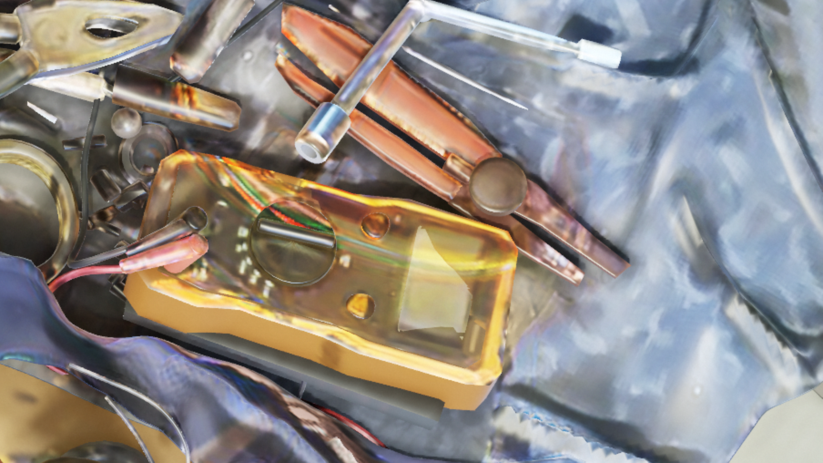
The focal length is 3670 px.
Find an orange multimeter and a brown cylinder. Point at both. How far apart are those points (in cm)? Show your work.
Orange multimeter: pixel (417, 322), depth ≈ 150.1 cm
Brown cylinder: pixel (184, 102), depth ≈ 154.3 cm
Difference across the image ≈ 13.2 cm
Depth difference = 154.3 - 150.1 = 4.2 cm
Straight-line distance = sqrt(difference across the image^2 + depth difference^2) = sqrt(13.2^2 + 4.2^2) = 13.9 cm
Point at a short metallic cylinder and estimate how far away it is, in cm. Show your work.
Position in the image: (219, 21)
Edges: (197, 20), (227, 42)
Apparent size = sqrt((227 - 197)^2 + (42 - 20)^2) = 37 px
Physical size ≈ 1.6 cm
Distance from the camera = focal length * physical size / apparent size = 3670 * 1.6 / 37 = 158.7 cm
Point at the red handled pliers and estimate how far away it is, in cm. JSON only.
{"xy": [397, 91], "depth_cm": 155.3}
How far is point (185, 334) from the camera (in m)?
1.516
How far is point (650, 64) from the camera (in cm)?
157.1
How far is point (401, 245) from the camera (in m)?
1.517
